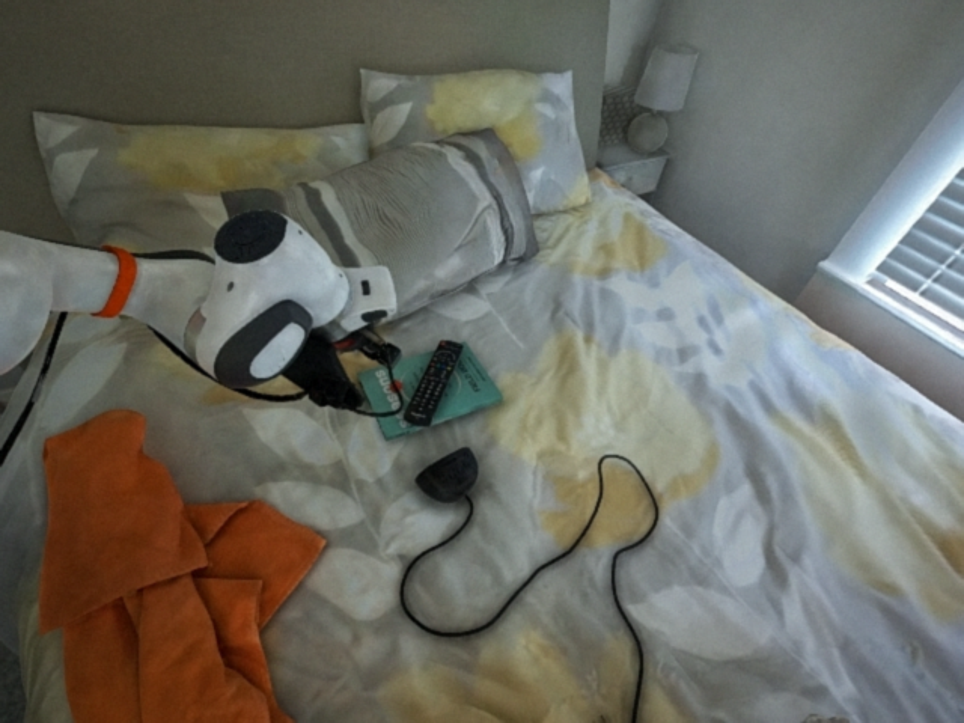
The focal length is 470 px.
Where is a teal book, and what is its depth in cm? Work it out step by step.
Pixel: (458, 395)
Opposite edges: (448, 384), (497, 402)
Size in pixels = √((497 − 448)² + (402 − 384)²) = 52 px
Physical size ≈ 9.8 cm
Depth = focal length × physical size ÷ size in pixels = 470 × 9.8 ÷ 52 = 88.6 cm
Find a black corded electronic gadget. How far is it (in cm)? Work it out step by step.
Pixel: (455, 470)
Opposite edges: (426, 493), (477, 463)
Size in pixels = √((477 − 426)² + (493 − 463)²) = 59 px
Physical size ≈ 9.5 cm
Depth = focal length × physical size ÷ size in pixels = 470 × 9.5 ÷ 59 = 75.7 cm
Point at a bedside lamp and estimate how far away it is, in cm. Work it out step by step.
Pixel: (669, 59)
Opposite edges: (637, 89), (682, 107)
Size in pixels = √((682 − 637)² + (107 − 89)²) = 48 px
Physical size ≈ 16.6 cm
Depth = focal length × physical size ÷ size in pixels = 470 × 16.6 ÷ 48 = 162.5 cm
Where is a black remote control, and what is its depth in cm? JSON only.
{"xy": [451, 353], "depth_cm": 92.8}
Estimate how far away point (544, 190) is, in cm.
130.3
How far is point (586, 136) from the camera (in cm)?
153.6
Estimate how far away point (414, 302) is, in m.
1.007
